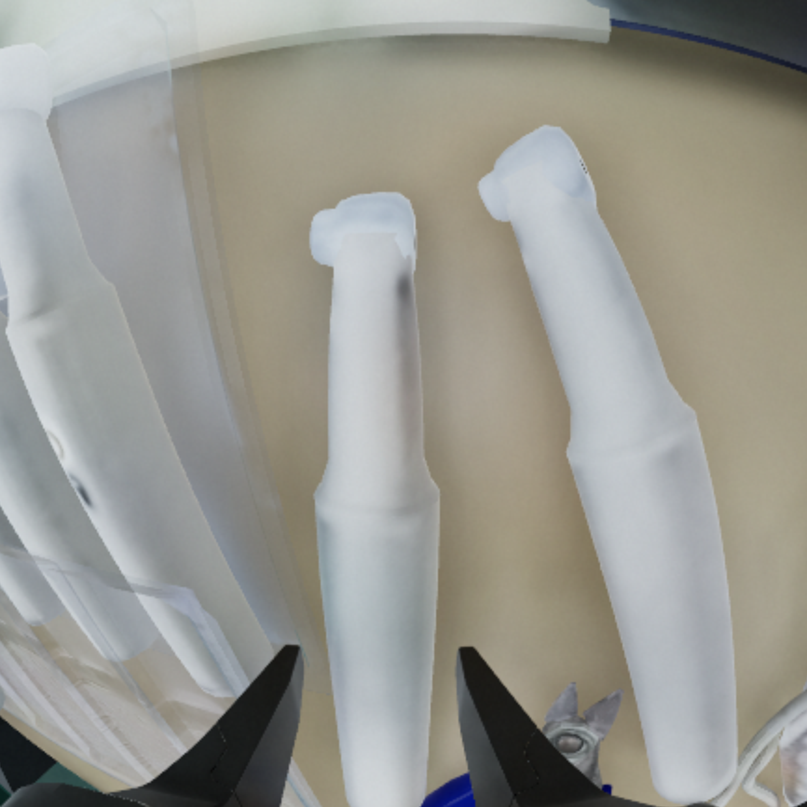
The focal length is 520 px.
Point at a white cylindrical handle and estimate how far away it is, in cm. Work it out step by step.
Position in the image: (377, 740)
Endpoints: (315, 512), (439, 503)
Size in pixels = √((439 - 315)² + (512 - 503)²) = 124 px
Real size ≈ 3.0 cm
Distance from the camera = focal length · real size / size in pixels = 520 · 3.0 / 124 = 12.6 cm
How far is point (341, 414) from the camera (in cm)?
11.7
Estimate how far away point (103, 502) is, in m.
0.113
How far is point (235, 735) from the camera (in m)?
0.086
